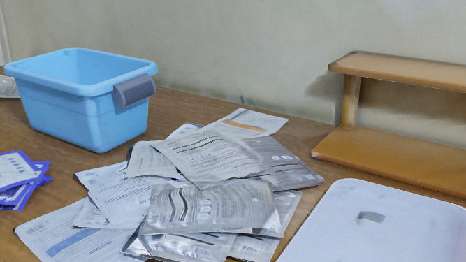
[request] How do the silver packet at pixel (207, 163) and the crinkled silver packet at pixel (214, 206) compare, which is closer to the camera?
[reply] The crinkled silver packet
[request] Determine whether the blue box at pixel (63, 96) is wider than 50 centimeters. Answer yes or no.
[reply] No
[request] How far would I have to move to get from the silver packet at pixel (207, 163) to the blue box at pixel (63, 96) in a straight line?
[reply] Roughly 26.1 centimeters
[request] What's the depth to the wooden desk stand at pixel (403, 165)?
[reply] Roughly 68.4 centimeters
